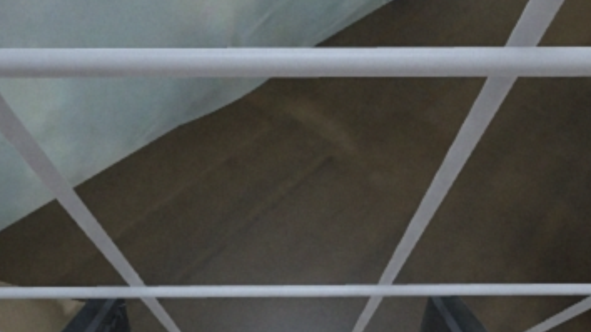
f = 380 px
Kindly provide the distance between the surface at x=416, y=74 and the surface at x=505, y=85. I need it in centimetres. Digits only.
1
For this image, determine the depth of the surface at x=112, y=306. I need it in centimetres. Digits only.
8
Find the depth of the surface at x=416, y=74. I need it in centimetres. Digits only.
3
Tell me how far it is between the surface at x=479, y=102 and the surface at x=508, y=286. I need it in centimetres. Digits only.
5
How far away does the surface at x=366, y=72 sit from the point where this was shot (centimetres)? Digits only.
3
